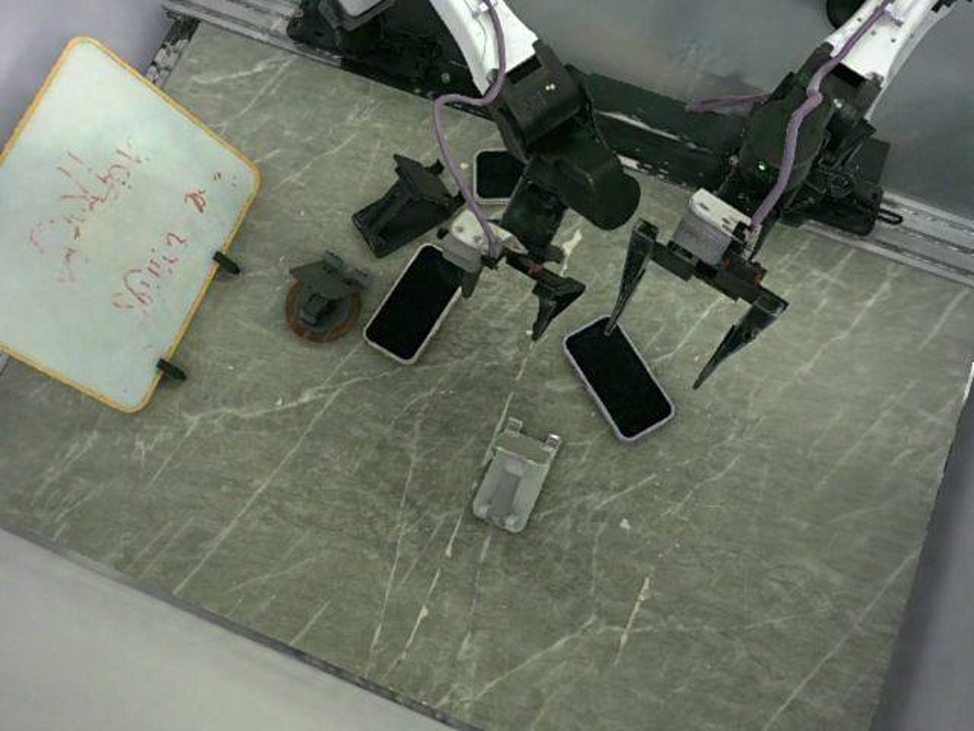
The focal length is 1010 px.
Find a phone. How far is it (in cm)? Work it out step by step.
Location: (623, 399)
Edge pixels: (585, 325), (651, 430)
Size in the image = sqrt((651 - 585)^2 + (430 - 325)^2) = 124 px
True size ≈ 15.1 cm
Depth = focal length * true size / size in the image = 1010 * 15.1 / 124 = 123.0 cm
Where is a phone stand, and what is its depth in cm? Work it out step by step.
Location: (326, 309)
Edge pixels: (310, 340), (336, 255)
Size in the image = sqrt((336 - 310)^2 + (340 - 255)^2) = 89 px
True size ≈ 11.3 cm
Depth = focal length * true size / size in the image = 1010 * 11.3 / 89 = 128.2 cm
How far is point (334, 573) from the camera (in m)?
1.168
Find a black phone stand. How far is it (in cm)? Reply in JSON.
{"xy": [420, 195], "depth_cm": 120.2}
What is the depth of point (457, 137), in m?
1.331
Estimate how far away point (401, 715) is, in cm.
101.7
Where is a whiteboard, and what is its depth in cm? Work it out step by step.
Location: (110, 267)
Edge pixels: (29, 364), (168, 96)
Size in the image = sqrt((168 - 29)^2 + (364 - 96)^2) = 302 px
True size ≈ 35.1 cm
Depth = focal length * true size / size in the image = 1010 * 35.1 / 302 = 117.4 cm
